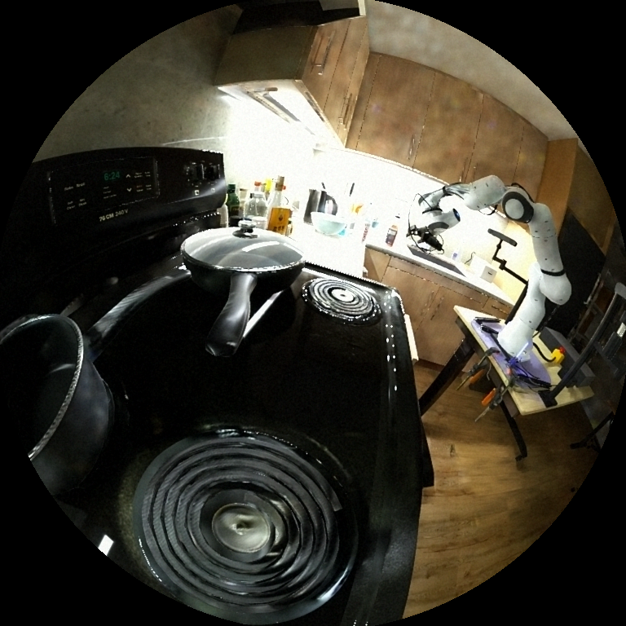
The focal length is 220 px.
the black frying pan at (x=226, y=328) depth (from camera):
0.181 m.
spatial distance the cabinet door at (x=451, y=128) to the black frying pan at (x=226, y=328):
1.865 m.
distance camera to the surface at (x=342, y=400):
0.267 m.
viewer distance to the clear glass pan lid at (x=247, y=244):
0.378 m.
depth diff the cabinet door at (x=451, y=128) - the black saucepan at (x=82, y=401):
0.840 m.
